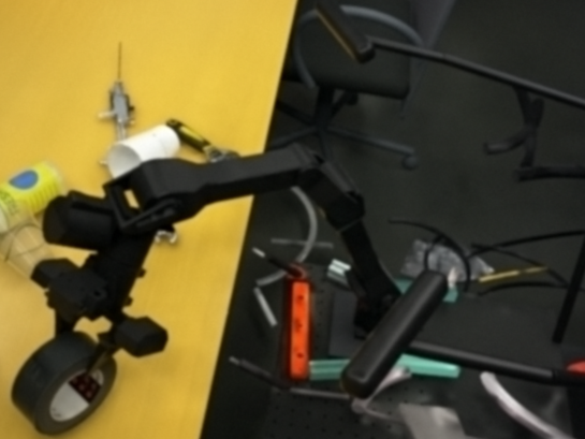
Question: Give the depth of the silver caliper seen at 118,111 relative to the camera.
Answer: roughly 1.552 metres

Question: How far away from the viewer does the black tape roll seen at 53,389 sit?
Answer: roughly 1.020 metres

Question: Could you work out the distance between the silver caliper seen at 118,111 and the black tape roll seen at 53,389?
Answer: roughly 0.666 metres

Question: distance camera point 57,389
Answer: roughly 1.027 metres

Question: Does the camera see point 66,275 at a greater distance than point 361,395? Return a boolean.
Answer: true

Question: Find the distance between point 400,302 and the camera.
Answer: roughly 0.836 metres

